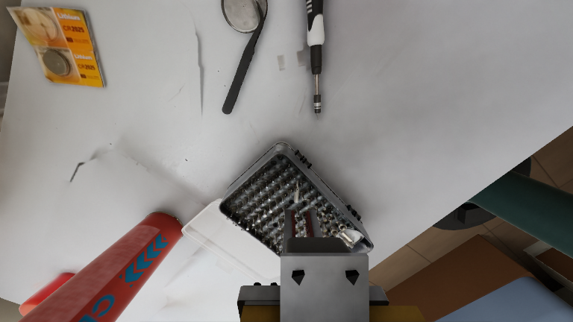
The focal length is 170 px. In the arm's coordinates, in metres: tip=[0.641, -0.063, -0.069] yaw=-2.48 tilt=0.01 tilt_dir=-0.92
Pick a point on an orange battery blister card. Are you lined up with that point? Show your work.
Orange battery blister card: pixel (51, 21)
Spot straight below the gripper: (297, 199)
Error right in the picture ≈ -0.217 m
Error up in the picture ≈ 0.159 m
Picture right, in the arm's axes = (cos(yaw), sin(yaw)) = (cos(-2.48), sin(-2.48)) = (-0.789, -0.614)
Picture up, in the arm's axes = (-sin(yaw), cos(yaw)) = (0.614, -0.789)
Move = error right * picture right + error up * picture up = -0.217 * (-0.789, -0.614) + 0.159 * (0.614, -0.789) = (0.269, 0.008) m
New position = tip + move = (0.641, -0.063) + (0.269, 0.008) = (0.910, -0.055) m
Length of the move = sqrt(0.269^2 + 0.008^2) = 0.269 m
Lined up (within 0.02 m)? 0.269 >= 0.02, so no
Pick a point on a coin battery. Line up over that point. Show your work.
Coin battery: pixel (52, 60)
Spot straight below the gripper: (297, 199)
Error right in the picture ≈ -0.232 m
Error up in the picture ≈ 0.129 m
Picture right, in the arm's axes = (cos(yaw), sin(yaw)) = (cos(-2.48), sin(-2.48)) = (-0.789, -0.614)
Picture up, in the arm's axes = (-sin(yaw), cos(yaw)) = (0.614, -0.789)
Move = error right * picture right + error up * picture up = -0.232 * (-0.789, -0.614) + 0.129 * (0.614, -0.789) = (0.262, 0.041) m
New position = tip + move = (0.641, -0.063) + (0.262, 0.041) = (0.903, -0.022) m
Length of the move = sqrt(0.262^2 + 0.041^2) = 0.265 m
Lined up before the move (within 0.02 m)? 0.265 >= 0.02, so no
